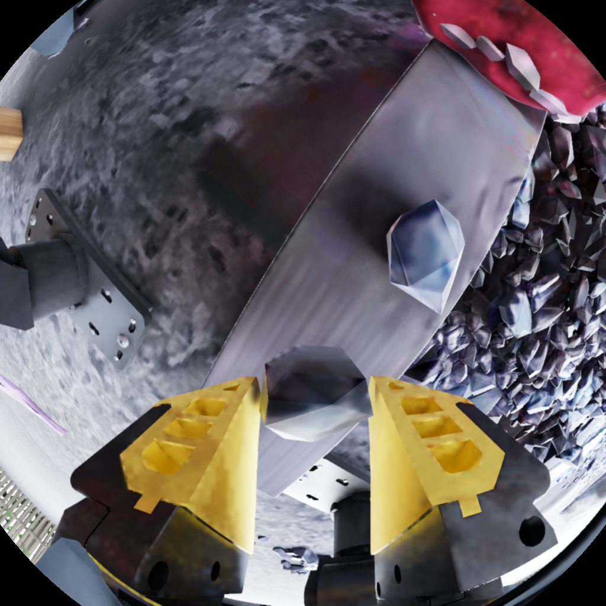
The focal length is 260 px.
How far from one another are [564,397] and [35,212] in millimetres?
555

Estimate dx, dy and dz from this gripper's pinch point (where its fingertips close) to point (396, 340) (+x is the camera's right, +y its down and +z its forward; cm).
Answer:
(3.8, -1.3, 1.8)

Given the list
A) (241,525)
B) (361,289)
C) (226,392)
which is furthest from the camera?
(361,289)

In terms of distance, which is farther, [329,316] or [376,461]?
[329,316]

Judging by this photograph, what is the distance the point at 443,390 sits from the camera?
184mm

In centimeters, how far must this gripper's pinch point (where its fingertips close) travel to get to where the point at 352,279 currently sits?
4.5

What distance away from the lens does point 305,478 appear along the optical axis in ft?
0.633

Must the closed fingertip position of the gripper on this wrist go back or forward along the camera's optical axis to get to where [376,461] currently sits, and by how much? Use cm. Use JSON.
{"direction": "back", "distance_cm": 2.3}

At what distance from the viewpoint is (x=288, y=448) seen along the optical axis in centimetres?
12.9

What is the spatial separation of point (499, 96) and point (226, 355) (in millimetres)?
196

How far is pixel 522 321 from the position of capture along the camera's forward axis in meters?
0.131

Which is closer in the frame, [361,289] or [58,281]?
[361,289]

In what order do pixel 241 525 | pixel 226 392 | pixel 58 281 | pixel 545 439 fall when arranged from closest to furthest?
pixel 241 525 < pixel 226 392 < pixel 58 281 < pixel 545 439

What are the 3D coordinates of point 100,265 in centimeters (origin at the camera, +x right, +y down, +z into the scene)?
(-16.1, -3.0, 16.1)

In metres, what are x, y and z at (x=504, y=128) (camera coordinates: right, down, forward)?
(0.101, -0.088, 0.081)

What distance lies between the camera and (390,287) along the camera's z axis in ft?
0.342

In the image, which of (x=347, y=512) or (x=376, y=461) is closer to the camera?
(x=376, y=461)

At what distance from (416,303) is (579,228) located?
15.0cm

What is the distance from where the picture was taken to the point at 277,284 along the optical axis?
10.6 centimetres

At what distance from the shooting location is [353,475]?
0.192 meters

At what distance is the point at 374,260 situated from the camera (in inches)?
4.01

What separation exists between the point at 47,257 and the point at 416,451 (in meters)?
0.233

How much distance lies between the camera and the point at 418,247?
76mm

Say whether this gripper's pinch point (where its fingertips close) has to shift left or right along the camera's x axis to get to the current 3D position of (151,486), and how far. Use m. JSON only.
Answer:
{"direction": "left", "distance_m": 0.031}

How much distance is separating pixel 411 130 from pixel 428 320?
0.085 metres

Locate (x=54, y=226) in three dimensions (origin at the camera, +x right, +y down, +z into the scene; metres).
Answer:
(-0.229, -0.070, 0.151)
